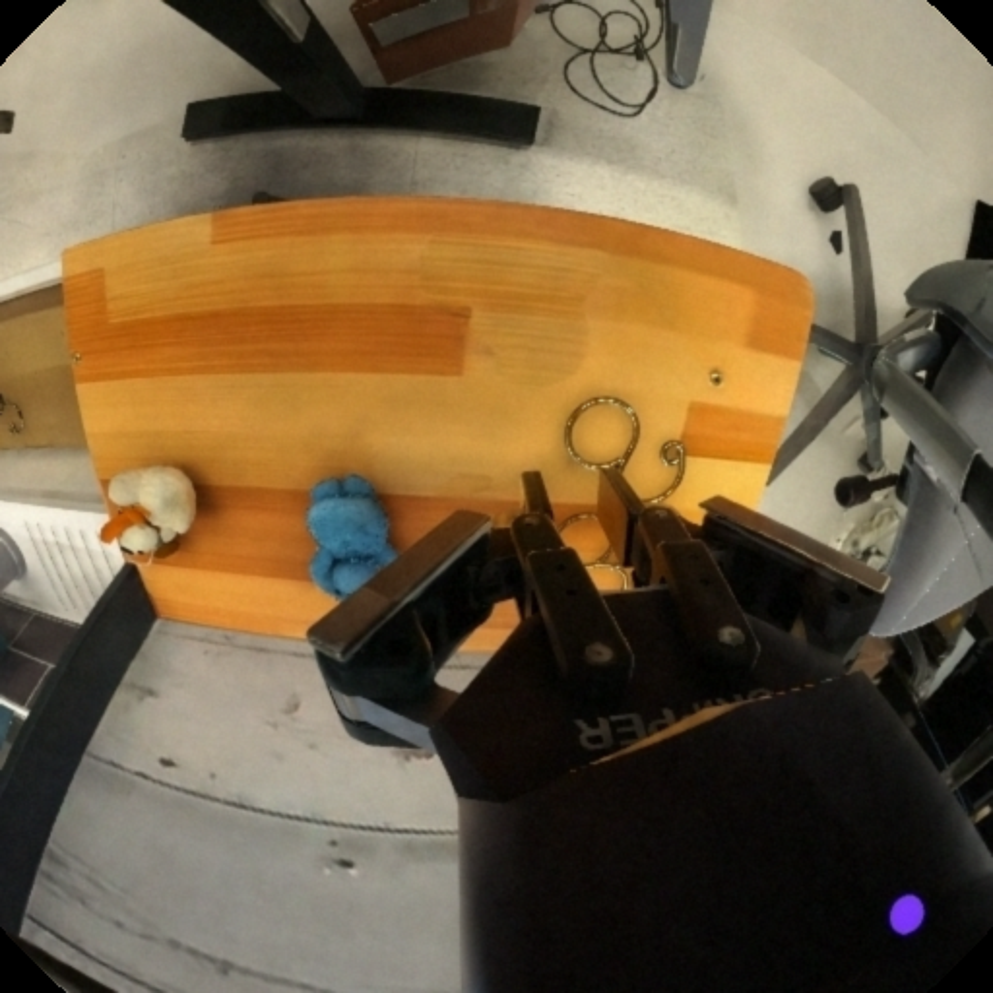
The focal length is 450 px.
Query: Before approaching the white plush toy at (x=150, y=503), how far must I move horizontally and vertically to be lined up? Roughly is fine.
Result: Left by 20 cm; down by 1 cm.
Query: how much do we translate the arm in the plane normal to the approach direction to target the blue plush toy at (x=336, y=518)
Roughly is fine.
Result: Left by 10 cm; down by 2 cm.
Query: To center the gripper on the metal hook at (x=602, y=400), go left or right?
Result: Right.
